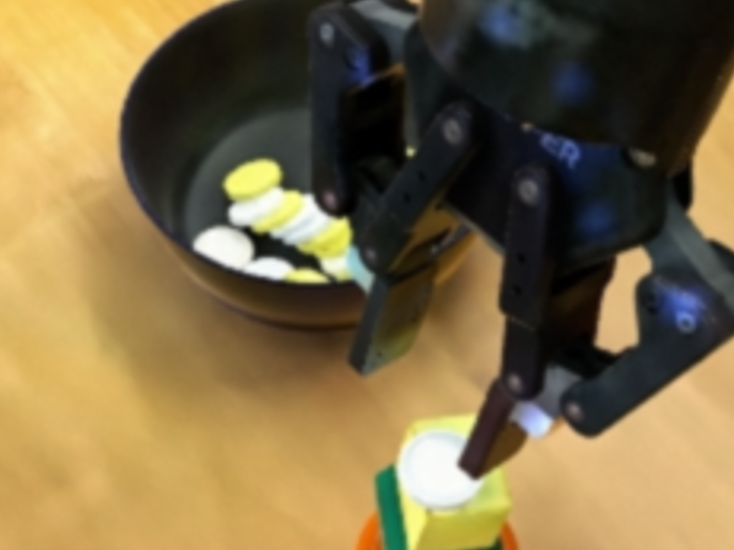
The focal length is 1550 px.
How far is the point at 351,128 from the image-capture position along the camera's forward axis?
0.410m

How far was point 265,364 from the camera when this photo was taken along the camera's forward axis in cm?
67.7

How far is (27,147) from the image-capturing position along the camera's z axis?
746 mm

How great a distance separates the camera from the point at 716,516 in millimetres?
635

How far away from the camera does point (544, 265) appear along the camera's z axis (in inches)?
14.48

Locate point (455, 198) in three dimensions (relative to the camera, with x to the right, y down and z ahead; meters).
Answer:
(0.022, -0.019, 0.388)

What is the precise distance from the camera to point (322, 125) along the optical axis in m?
0.411

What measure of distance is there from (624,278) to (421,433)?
249 millimetres

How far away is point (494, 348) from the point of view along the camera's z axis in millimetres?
682

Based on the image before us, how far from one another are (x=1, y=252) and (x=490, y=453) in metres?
0.358

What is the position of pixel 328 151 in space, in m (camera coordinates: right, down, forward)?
(-0.010, -0.033, 0.413)

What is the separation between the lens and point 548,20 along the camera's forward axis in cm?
31.4

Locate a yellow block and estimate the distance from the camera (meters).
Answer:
[421,542], 0.483 meters
